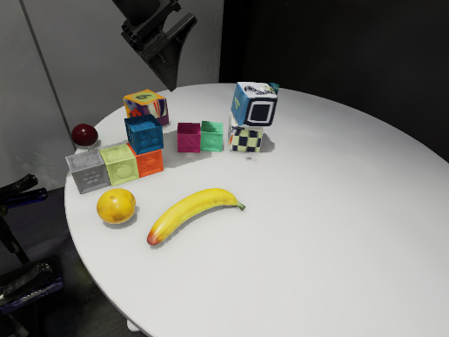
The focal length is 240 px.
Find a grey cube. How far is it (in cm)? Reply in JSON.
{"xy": [83, 165], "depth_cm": 43.0}
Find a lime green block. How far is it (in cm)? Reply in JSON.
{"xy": [118, 167], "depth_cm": 45.5}
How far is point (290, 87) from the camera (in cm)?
137.7
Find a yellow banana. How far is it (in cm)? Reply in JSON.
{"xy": [201, 205], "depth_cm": 42.0}
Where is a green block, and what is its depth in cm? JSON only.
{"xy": [207, 130], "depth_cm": 57.9}
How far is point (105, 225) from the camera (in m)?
0.399
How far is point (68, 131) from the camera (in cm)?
125.5
